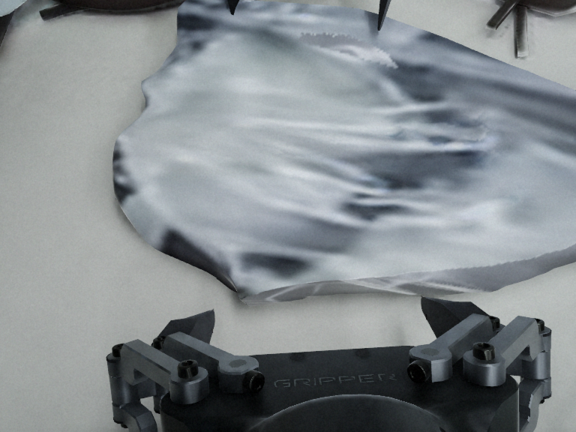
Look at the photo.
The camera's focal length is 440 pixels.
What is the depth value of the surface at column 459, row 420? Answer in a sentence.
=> That's 100 mm.
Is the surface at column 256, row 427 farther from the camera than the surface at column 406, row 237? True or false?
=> false
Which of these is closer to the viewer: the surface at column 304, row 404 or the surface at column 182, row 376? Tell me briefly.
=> The surface at column 304, row 404.
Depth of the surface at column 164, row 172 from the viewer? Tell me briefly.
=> About 261 mm.
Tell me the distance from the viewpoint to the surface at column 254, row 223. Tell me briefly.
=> About 250 mm.
